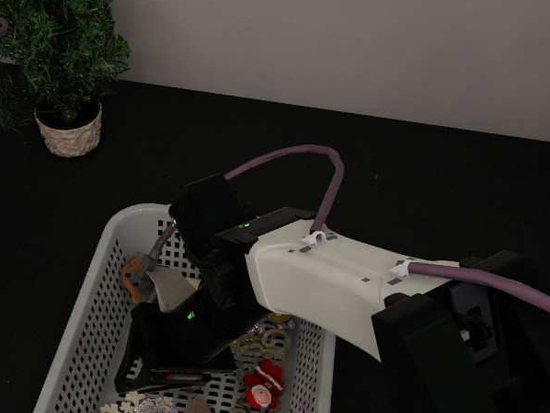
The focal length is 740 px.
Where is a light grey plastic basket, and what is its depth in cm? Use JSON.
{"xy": [140, 220], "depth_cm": 86.7}
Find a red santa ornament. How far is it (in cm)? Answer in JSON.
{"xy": [263, 393], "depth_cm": 78.5}
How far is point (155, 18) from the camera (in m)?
1.124
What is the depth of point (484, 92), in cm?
111.2
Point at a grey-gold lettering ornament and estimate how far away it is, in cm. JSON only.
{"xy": [284, 353], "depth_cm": 84.5}
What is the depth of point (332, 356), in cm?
73.2
